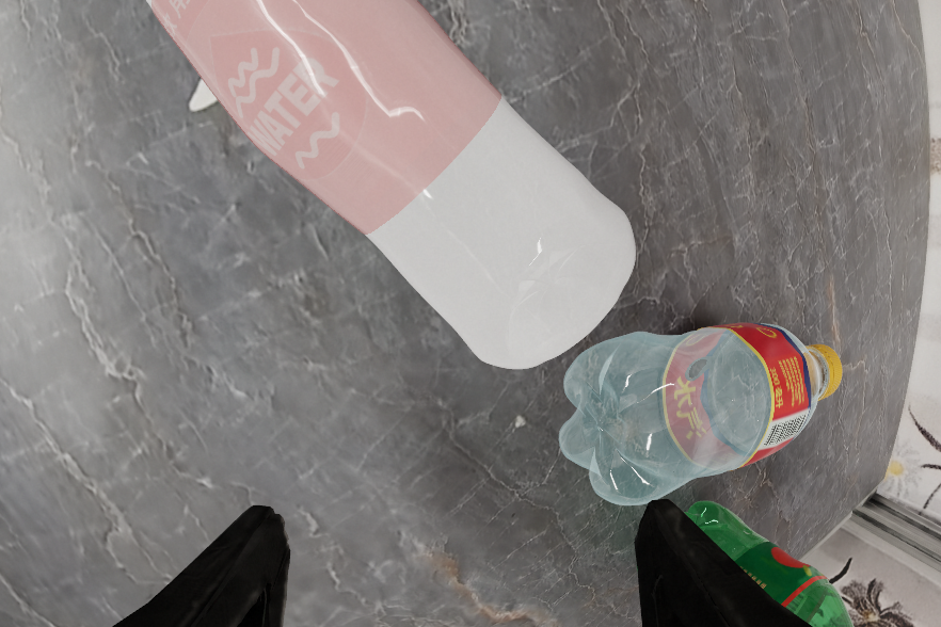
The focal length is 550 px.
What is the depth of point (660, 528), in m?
0.08
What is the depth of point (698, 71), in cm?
21.1
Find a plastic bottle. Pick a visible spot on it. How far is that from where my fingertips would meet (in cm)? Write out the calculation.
Where the fingertips would meet: pixel (461, 543), depth ≈ 9.1 cm
Plastic bottle: pixel (354, 116), depth ≈ 11.4 cm
Forward = object depth - fingertip depth = 11.4 - 9.1 = 2.3 cm
Right of the fingertips ≈ -2.2 cm
Down from the fingertips ≈ -8.1 cm
Straight-line distance = √(forward² + right² + down²) = √(2.3² + (-2.2)² + (-8.1)²) = 8.7 cm
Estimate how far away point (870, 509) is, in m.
0.42
